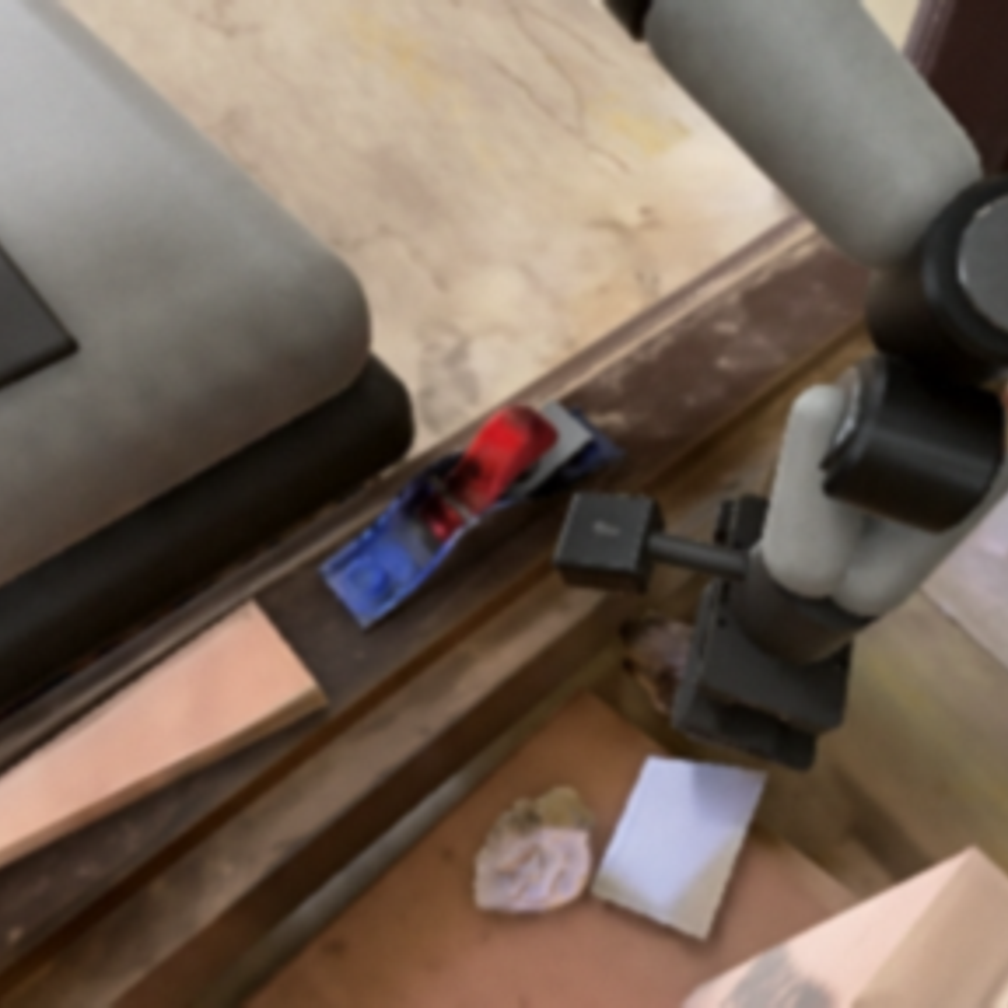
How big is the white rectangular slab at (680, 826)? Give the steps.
Actual size ≈ 7.9 cm
Opposite edges: (647, 915), (705, 763)
Size in pixels = √((705 - 647)² + (915 - 763)²) = 163 px
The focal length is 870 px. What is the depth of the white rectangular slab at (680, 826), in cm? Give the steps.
Distance = focal length × actual size / size in pixels = 870 × 7.9 / 163 = 42.2 cm
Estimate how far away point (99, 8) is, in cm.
92.9
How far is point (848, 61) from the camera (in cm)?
27.9
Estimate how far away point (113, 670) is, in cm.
43.3
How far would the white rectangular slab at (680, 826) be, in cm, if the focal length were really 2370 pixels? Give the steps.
Distance = focal length × actual size / size in pixels = 2370 × 7.9 / 163 = 114.9 cm
